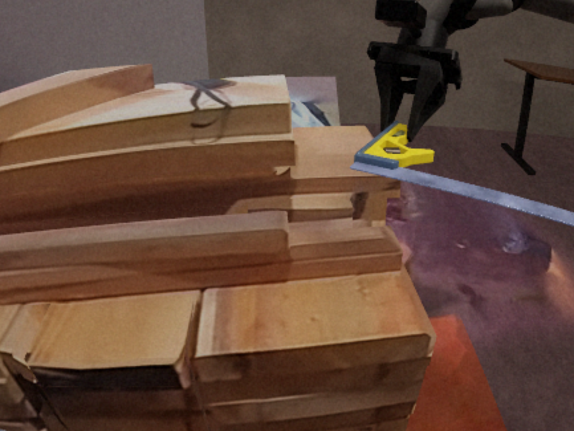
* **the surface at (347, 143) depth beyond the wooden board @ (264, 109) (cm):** 16.9
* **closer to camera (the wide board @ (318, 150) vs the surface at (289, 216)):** surface at (289, 216)
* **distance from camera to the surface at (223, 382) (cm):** 39.6
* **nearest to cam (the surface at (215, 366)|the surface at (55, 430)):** surface at (215, 366)
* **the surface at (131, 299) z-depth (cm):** 45.1
